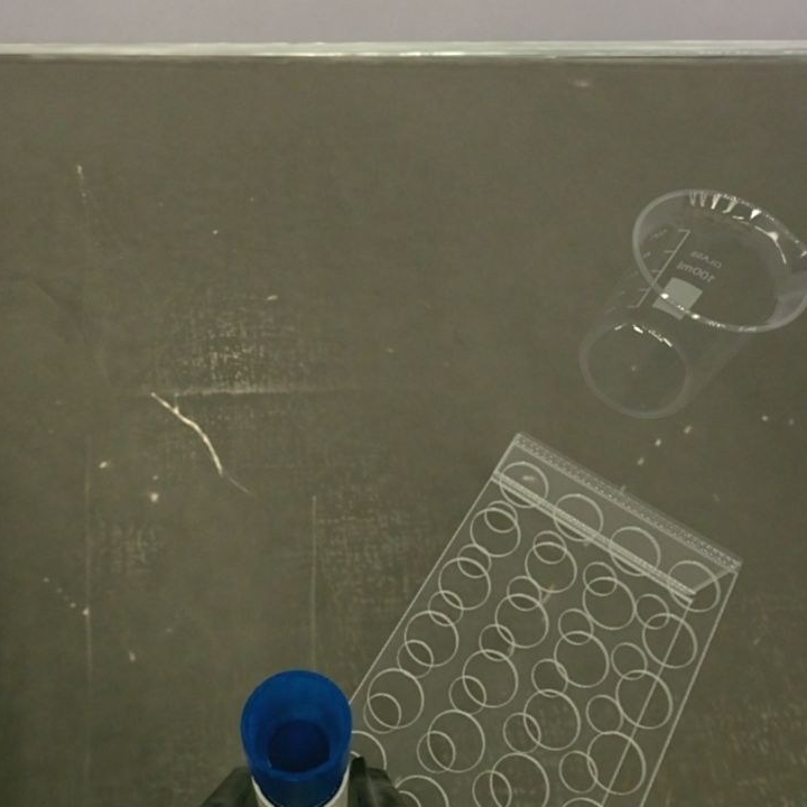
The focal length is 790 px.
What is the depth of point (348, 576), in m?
0.259
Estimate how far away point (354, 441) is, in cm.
28.4
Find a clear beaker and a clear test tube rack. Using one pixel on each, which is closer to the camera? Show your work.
Clear beaker: pixel (656, 334), depth: about 25.7 cm
Clear test tube rack: pixel (621, 640), depth: about 22.1 cm
Depths: 22.1 < 25.7
Closer to the camera: clear test tube rack
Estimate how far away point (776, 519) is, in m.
0.282
